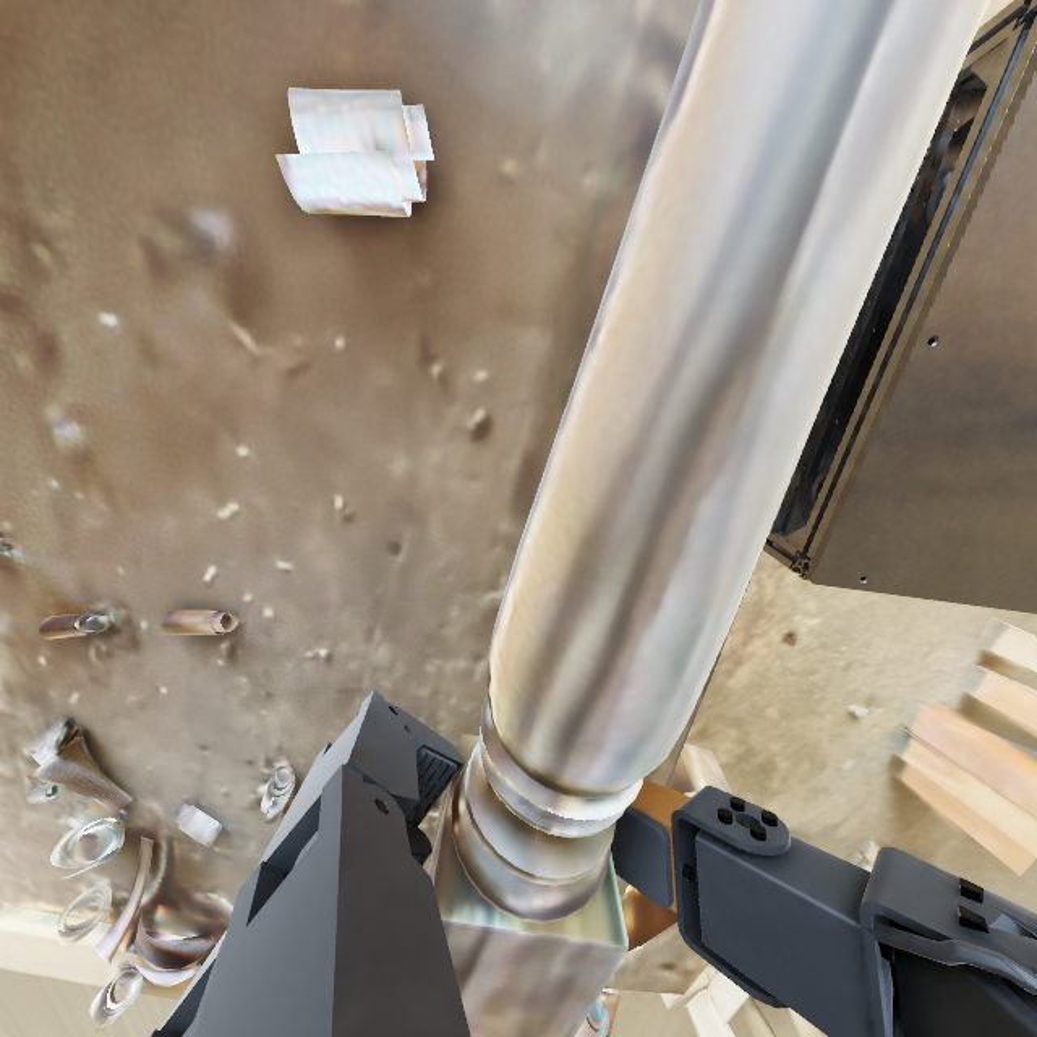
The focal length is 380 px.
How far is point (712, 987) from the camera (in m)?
1.166
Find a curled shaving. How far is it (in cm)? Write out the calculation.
Pixel: (334, 167)
Endpoints: (300, 150), (432, 155)
Size in the image = √((432 - 300)² + (155 - 150)²) = 132 px
Actual size ≈ 3.0 cm
Depth = focal length × actual size / size in the image = 380 × 3.0 / 132 = 8.6 cm
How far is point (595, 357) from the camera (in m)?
0.072
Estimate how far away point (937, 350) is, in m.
0.362
